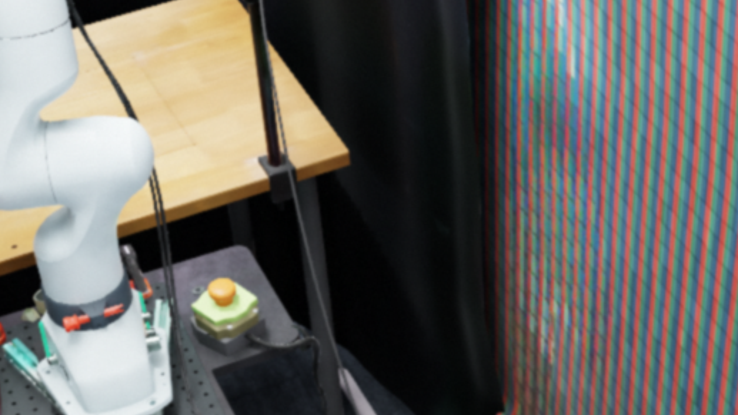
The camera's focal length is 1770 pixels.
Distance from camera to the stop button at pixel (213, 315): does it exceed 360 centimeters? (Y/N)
N
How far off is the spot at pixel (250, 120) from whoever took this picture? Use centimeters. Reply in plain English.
300 centimeters or so.
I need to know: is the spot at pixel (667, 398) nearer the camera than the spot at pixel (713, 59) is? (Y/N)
N
